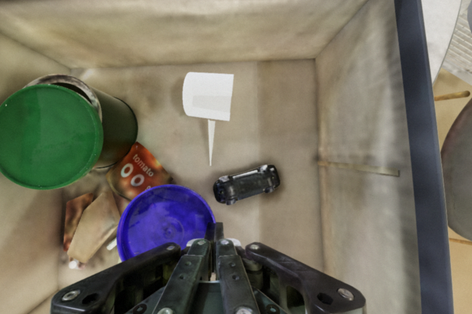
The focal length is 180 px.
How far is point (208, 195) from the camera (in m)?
0.203
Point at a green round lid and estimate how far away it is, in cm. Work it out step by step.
Position in the image: (36, 153)
Endpoints: (45, 83), (45, 190)
Size in the image = 190 − 83 = 107 px
Actual size ≈ 8.6 cm
Depth = focal length × actual size / size in the image = 180 × 8.6 / 107 = 14.5 cm
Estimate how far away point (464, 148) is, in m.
0.461
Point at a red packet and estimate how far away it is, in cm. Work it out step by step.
Position in the image: (143, 170)
Endpoints: (119, 195), (156, 159)
Size in the image = √((156 − 119)² + (195 − 159)²) = 52 px
Actual size ≈ 6.0 cm
Depth = focal length × actual size / size in the image = 180 × 6.0 / 52 = 20.8 cm
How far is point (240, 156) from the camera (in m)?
0.205
